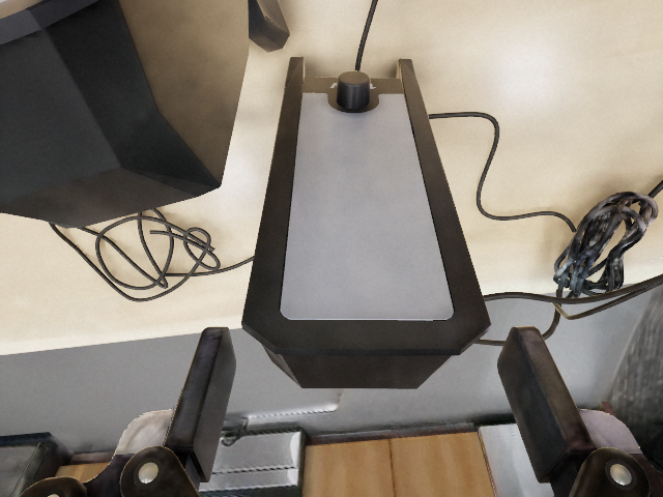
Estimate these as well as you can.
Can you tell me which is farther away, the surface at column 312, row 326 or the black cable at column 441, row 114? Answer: Of the surface at column 312, row 326 and the black cable at column 441, row 114, the one farther from the camera is the black cable at column 441, row 114.
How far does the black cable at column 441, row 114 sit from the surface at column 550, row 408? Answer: The 3D distance between the surface at column 550, row 408 and the black cable at column 441, row 114 comes to 17.6 cm.
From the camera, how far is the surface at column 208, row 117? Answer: The surface at column 208, row 117 lies at roughly 10.4 cm from the camera.
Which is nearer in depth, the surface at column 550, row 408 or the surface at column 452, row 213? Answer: Looking at the surface at column 550, row 408 and the surface at column 452, row 213, the camera sits closer to the surface at column 550, row 408.
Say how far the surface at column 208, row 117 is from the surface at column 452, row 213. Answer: The distance separating the surface at column 208, row 117 and the surface at column 452, row 213 is roughly 7.9 cm.
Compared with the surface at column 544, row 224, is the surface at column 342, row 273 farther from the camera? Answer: No.
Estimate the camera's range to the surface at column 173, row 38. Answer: From the viewpoint of this photo, the surface at column 173, row 38 is 8.7 cm away.
